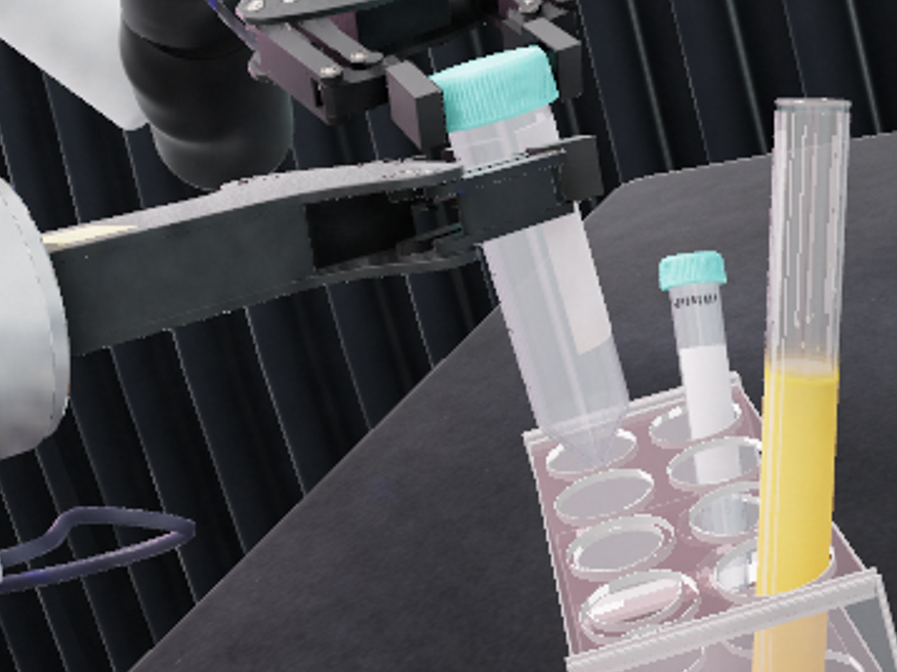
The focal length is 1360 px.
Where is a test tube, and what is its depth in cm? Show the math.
Pixel: (790, 562)
Edges: (764, 346), (839, 349)
Size in the image = sqrt((839 - 764)^2 + (349 - 346)^2) = 75 px
Physical size ≈ 1.8 cm
Distance = focal length * physical size / size in the image = 1360 * 1.8 / 75 = 32.6 cm
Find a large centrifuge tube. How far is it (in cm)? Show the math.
Pixel: (577, 322)
Edges: (516, 355), (610, 329)
Size in the image = sqrt((610 - 516)^2 + (355 - 329)^2) = 98 px
Physical size ≈ 2.6 cm
Distance = focal length * physical size / size in the image = 1360 * 2.6 / 98 = 36.1 cm
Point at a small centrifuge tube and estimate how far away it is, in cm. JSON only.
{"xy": [697, 309], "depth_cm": 45.0}
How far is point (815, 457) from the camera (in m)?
0.335
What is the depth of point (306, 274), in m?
0.298
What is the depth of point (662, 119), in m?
1.254
